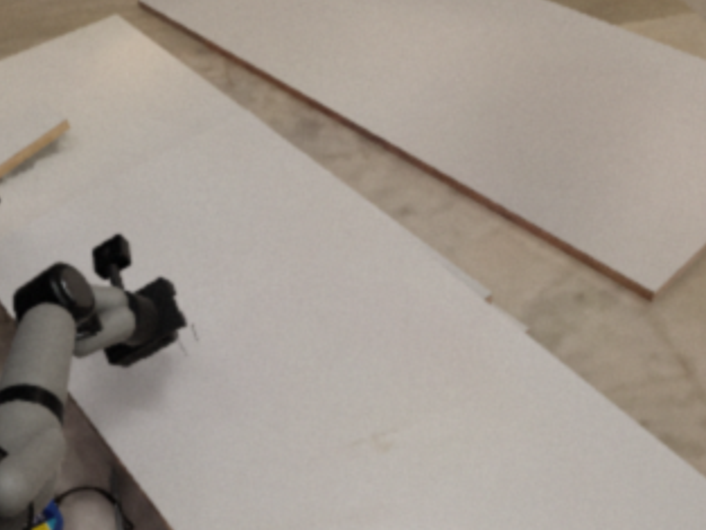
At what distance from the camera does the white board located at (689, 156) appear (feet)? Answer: 5.1 feet
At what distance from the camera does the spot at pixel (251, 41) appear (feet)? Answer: 6.1 feet
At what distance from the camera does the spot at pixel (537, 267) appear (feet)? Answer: 4.6 feet
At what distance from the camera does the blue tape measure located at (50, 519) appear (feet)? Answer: 3.5 feet
